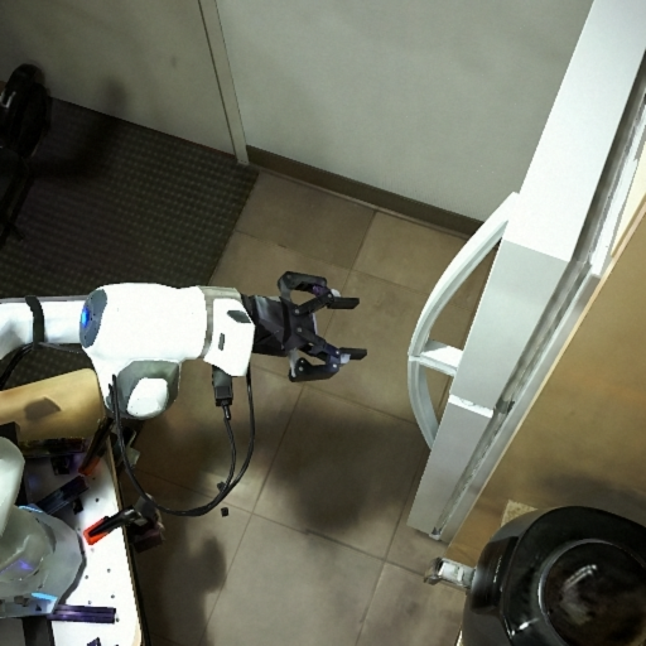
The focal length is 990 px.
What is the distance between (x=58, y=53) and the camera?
2665 millimetres

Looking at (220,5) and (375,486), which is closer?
(220,5)

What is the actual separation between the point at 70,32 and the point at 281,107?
0.590 metres

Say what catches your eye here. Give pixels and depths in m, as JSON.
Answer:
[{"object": "fridge door", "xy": [535, 256], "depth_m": 0.880}]

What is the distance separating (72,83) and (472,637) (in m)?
2.027

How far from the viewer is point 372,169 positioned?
8.497 ft

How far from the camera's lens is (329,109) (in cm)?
239.4

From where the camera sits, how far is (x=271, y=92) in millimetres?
2425

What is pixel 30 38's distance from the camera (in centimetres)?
264.6

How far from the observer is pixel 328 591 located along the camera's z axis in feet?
7.842

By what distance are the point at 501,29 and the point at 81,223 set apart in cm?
136.8

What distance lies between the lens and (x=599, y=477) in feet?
4.274

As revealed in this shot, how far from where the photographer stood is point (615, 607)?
1.214 metres

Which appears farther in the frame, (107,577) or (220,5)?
(220,5)

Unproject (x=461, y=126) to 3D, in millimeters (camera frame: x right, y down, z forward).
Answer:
(316, -448, 2253)

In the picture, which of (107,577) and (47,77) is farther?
(47,77)

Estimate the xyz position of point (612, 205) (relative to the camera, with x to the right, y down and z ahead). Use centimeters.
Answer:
(26.8, -10.9, 91.3)

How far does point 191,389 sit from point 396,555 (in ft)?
2.233
